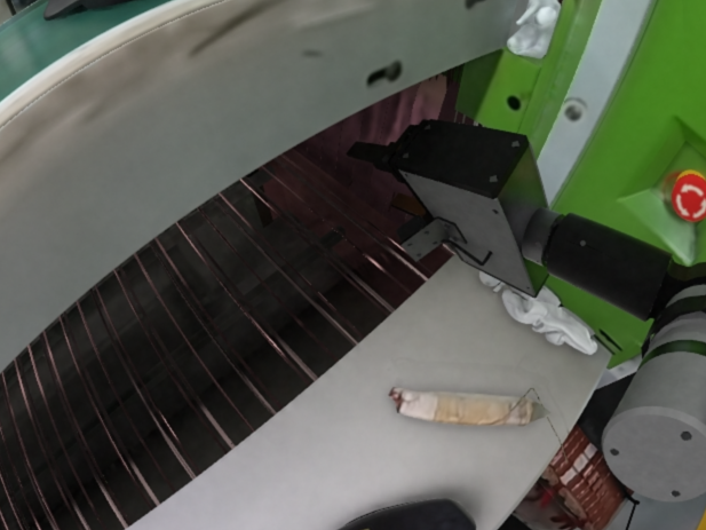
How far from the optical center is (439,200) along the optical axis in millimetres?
227

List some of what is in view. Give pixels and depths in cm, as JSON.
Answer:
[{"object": "white rag", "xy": [570, 331], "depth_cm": 33.7}]

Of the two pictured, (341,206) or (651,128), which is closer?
(651,128)

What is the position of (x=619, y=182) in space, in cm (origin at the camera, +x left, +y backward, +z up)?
(-22.6, -23.4, 6.9)

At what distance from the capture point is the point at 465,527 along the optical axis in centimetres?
21.8

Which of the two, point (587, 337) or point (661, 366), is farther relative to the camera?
point (587, 337)

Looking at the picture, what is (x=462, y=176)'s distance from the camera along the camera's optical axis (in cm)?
18.3

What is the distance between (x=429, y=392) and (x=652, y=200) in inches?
10.77

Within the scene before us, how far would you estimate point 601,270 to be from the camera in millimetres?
163

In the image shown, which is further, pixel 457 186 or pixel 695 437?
pixel 457 186

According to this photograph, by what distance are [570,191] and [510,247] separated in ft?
0.450

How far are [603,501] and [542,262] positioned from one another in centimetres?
59.1

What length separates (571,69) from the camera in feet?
0.696

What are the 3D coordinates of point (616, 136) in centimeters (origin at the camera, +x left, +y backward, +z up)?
(-20.9, -21.3, 10.2)

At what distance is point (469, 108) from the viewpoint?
0.316 meters

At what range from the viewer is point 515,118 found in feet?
0.929

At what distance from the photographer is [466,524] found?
219 millimetres

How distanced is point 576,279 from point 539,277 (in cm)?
7.2
